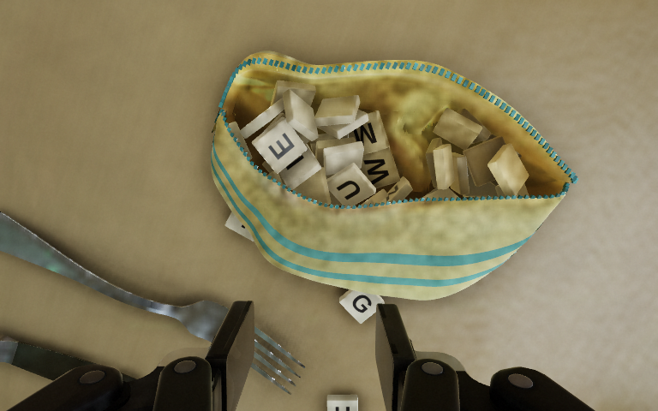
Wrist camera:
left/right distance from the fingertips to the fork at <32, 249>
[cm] Left 16.2 cm
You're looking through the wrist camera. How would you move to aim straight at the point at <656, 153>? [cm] Right 17.7 cm, up 5.8 cm
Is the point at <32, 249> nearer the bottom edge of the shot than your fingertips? No
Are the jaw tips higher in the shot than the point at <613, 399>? Yes
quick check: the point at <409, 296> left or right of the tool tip Right
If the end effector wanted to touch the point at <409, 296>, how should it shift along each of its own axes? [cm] Right 4.6 cm, down 1.5 cm, forward 6.2 cm
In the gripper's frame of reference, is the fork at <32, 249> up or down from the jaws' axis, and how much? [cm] Up 0.5 cm
